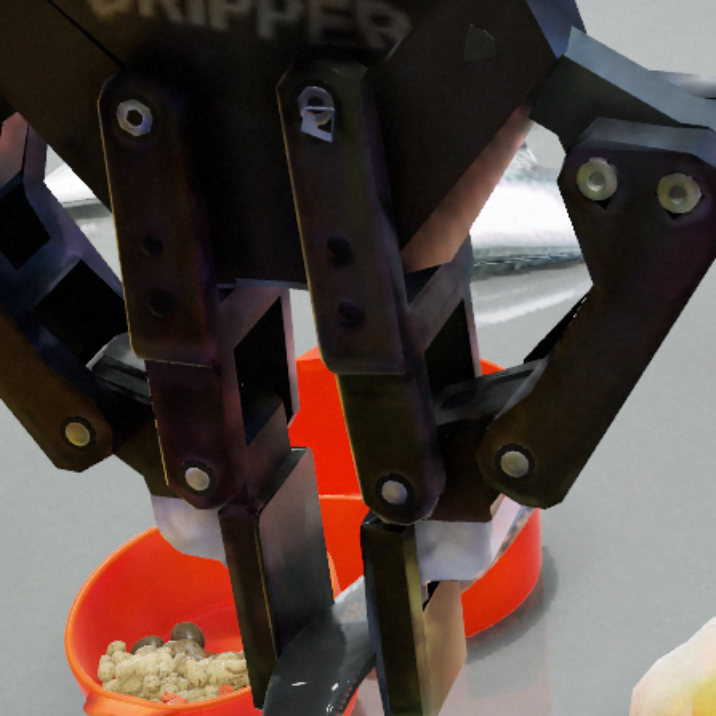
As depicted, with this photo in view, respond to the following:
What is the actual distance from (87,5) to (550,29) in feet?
0.198

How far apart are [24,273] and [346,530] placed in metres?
0.208

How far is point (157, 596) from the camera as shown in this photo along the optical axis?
1.700ft

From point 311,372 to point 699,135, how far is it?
32.5 cm

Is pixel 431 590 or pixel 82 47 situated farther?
pixel 431 590

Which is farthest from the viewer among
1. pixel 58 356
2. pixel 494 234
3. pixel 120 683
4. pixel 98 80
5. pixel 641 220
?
pixel 494 234

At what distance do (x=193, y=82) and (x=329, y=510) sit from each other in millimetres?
238

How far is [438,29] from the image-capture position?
27.0 cm

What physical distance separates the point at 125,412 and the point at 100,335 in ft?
0.069

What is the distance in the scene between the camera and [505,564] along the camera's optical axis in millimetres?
532

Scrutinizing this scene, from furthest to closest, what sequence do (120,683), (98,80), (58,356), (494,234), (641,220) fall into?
(494,234) > (120,683) > (58,356) > (98,80) > (641,220)

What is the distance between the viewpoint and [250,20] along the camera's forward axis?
0.905ft

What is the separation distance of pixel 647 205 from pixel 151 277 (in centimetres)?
6.9

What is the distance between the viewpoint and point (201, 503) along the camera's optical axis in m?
0.312

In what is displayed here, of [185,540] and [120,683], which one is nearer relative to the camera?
[185,540]

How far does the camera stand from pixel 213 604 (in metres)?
0.526

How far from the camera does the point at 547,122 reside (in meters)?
0.275

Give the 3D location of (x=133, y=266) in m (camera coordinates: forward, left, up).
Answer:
(0.292, 0.030, 0.012)

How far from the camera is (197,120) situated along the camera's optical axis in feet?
0.938

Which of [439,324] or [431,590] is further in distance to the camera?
[431,590]

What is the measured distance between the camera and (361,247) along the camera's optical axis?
27.9 centimetres

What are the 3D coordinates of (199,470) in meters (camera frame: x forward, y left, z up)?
(0.309, 0.023, -0.016)

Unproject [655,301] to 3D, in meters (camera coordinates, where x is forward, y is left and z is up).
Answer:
(0.272, -0.038, 0.007)
